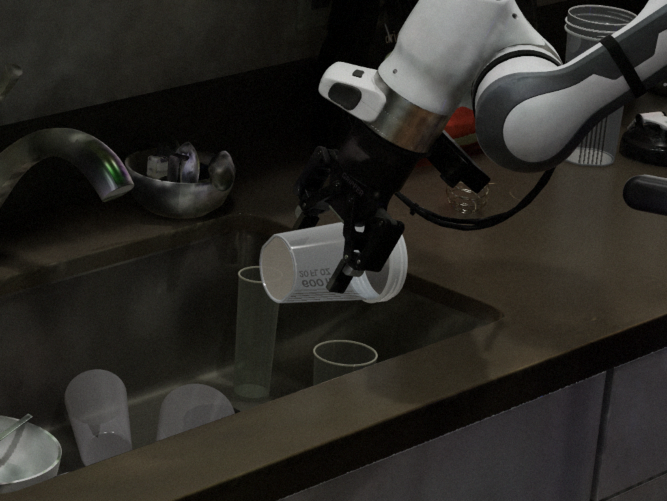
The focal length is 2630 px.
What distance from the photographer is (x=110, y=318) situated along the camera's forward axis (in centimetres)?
288.0

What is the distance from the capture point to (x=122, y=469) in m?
2.332

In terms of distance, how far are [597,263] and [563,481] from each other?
289mm

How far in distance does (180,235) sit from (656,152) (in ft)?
2.231

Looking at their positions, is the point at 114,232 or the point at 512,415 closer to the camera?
the point at 512,415

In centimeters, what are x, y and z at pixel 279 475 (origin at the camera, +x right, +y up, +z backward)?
(-4.9, -20.3, -238.5)

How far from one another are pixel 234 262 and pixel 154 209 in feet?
0.397

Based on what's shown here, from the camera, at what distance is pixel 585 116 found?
2.520m

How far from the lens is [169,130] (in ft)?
10.071

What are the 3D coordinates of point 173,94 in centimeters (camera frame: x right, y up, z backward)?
(-18.6, 18.0, -305.7)

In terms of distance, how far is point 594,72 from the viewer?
2507 millimetres

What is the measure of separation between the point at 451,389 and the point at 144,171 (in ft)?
1.987

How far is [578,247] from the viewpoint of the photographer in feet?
9.787

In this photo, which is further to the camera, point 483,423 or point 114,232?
point 114,232

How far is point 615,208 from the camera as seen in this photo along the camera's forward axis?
3124 millimetres

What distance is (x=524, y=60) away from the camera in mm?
2555
